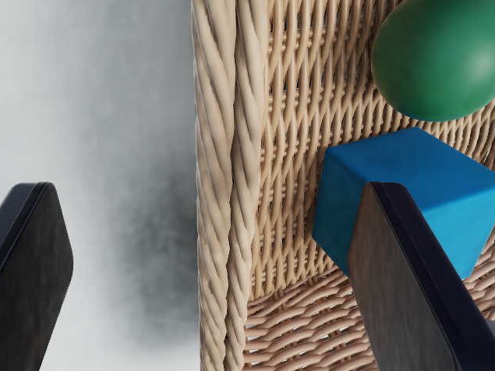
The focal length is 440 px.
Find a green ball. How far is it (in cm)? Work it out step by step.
Location: (422, 55)
Opposite edges: (397, 5), (492, 100)
Span in pixels = sqrt((492 - 397)**2 + (100 - 5)**2) = 134 px
True span ~ 4.2 cm
Distance = focal length * true span / span in pixels = 440 * 4.2 / 134 = 13.8 cm
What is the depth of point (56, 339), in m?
0.192
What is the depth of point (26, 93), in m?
0.132
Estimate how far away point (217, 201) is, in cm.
10.1
